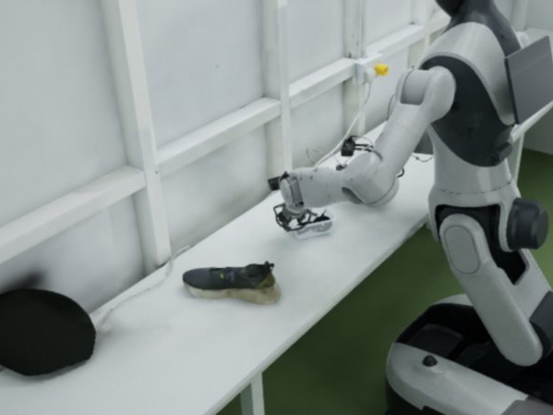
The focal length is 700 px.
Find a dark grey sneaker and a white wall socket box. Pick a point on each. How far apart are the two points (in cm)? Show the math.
Dark grey sneaker: at (259, 287), depth: about 188.7 cm
White wall socket box: at (372, 58), depth: about 265.2 cm
Difference across the image: about 88.4 cm
Depth difference = 265.2 - 188.7 = 76.5 cm
Total distance = sqrt(difference across the image^2 + depth difference^2) = sqrt(88.4^2 + 76.5^2) = 116.9 cm
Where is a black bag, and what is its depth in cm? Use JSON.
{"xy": [30, 326], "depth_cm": 170.6}
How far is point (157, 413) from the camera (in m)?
1.58
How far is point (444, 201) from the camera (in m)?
2.04
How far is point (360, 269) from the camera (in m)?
2.04
